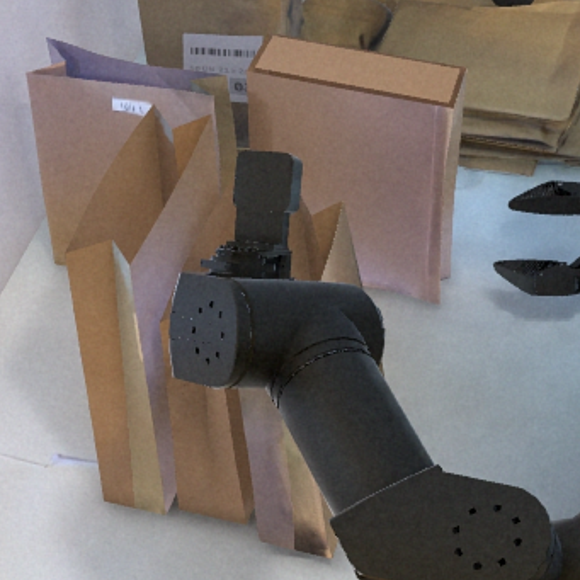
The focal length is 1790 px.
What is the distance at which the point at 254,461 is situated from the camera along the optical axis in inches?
64.41

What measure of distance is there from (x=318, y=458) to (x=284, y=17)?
0.959 m

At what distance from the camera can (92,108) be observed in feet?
6.076

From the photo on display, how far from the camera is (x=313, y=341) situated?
1217 millimetres

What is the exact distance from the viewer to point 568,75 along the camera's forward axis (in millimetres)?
2112

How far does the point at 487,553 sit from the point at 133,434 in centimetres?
70.1

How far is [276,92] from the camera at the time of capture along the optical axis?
183.5 centimetres

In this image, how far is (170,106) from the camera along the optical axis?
71.63 inches

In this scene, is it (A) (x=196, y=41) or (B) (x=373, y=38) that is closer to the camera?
(A) (x=196, y=41)

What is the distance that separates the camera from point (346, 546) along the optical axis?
3.556ft

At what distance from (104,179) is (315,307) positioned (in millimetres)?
438

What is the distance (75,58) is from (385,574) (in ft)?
3.132

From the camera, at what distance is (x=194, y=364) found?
1.249 metres

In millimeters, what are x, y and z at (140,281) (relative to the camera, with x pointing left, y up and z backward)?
(131, 7, -1567)

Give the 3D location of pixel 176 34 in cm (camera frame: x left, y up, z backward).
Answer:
(12.9, 29.0, -204.2)

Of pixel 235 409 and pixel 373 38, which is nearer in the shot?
pixel 235 409

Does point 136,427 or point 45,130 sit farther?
point 45,130
